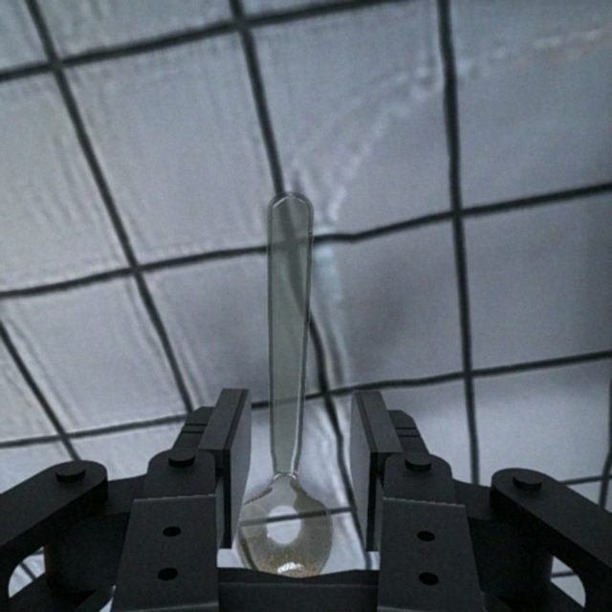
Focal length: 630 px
(1) How much distance separates the camera from point column 315, row 292? A rough figure will do.
Solution: It's roughly 15 cm from the lens.
(2) Kindly provide the distance between the grey spoon at column 311, row 544 and point column 8, row 263. A rough figure will do.
Solution: Estimated: 12 cm.
(3) In the actual world, point column 157, row 455 is how far from point column 512, row 492? A rough figure will do.
Solution: My estimate is 6 cm.
(4) please estimate depth for the grey spoon at column 311, row 544
A rough figure will do.
Solution: Looks like 20 cm.
(5) Point column 512, row 492: less than 20 cm from camera? (yes/no)
Solution: yes
(6) How far away from the viewer does point column 182, row 192 sit? A rough figure will do.
Solution: Point column 182, row 192 sits about 14 cm away.
(7) Point column 157, row 455 — depth? A rough figure will do.
Solution: The camera is 12 cm from point column 157, row 455.
